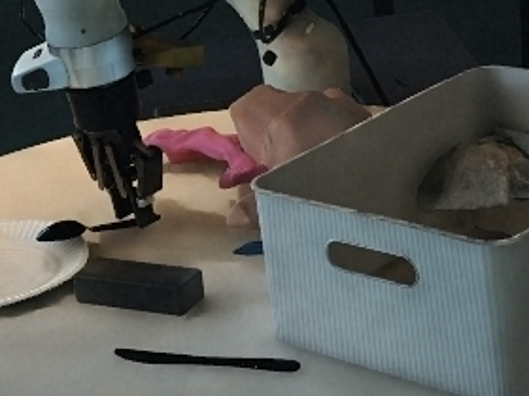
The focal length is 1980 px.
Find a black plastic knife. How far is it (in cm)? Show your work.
Location: (184, 359)
Edges: (117, 354), (300, 366)
Apparent span = √((300 − 117)² + (366 − 354)²) = 183 px
Real span ≈ 18.2 cm
Distance from the camera = focal length × real span / apparent span = 1980 × 18.2 / 183 = 196.9 cm
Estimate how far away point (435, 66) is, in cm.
318.8
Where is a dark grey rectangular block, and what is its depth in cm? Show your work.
Location: (101, 285)
Edges: (74, 278), (204, 294)
Apparent span = √((204 − 74)² + (294 − 278)²) = 131 px
Real span ≈ 13.4 cm
Distance from the camera = focal length × real span / apparent span = 1980 × 13.4 / 131 = 202.5 cm
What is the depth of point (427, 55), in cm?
324.3
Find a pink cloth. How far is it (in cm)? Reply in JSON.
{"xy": [189, 151], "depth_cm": 232.7}
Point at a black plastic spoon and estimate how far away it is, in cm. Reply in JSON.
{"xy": [46, 234], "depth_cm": 212.6}
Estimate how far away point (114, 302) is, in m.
2.001
